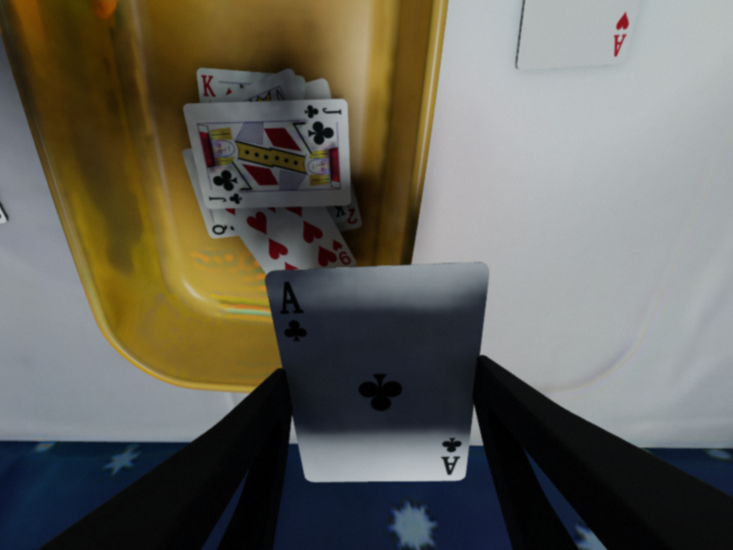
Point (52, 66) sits 14.7 centimeters from the camera.
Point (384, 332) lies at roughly 9.9 centimeters from the camera.
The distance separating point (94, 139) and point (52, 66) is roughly 3.3 centimeters.
